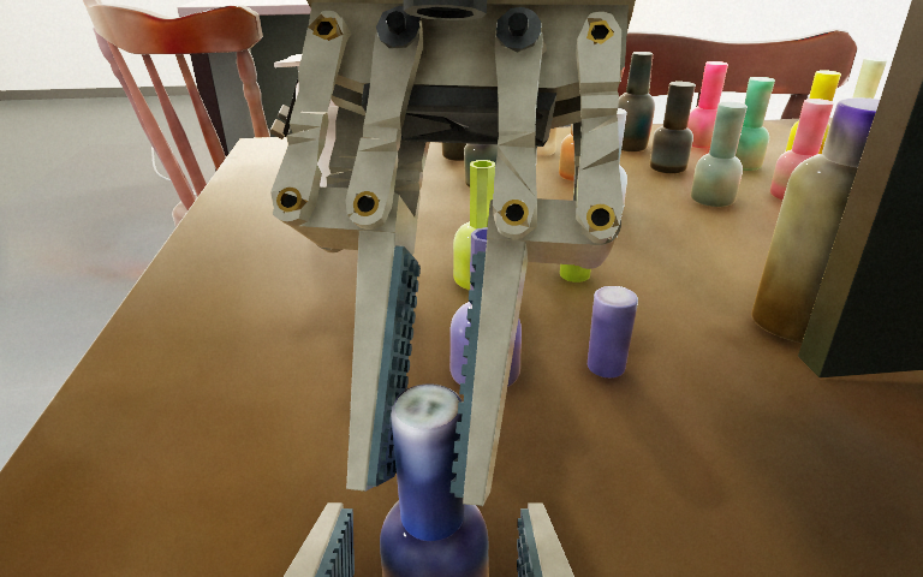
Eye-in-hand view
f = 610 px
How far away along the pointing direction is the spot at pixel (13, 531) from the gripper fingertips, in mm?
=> Roughly 24 millimeters
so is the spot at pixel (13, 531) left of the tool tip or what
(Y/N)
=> Y
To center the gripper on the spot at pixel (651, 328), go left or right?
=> Right
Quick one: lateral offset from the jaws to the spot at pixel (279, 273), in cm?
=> 9.5 centimeters to the left
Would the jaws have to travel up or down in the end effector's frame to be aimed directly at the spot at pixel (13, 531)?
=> Down
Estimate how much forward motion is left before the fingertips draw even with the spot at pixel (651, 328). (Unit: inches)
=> Roughly 5.1 inches
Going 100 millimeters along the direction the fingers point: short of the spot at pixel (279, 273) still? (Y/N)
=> Y
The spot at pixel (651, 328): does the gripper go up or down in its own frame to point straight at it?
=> Up
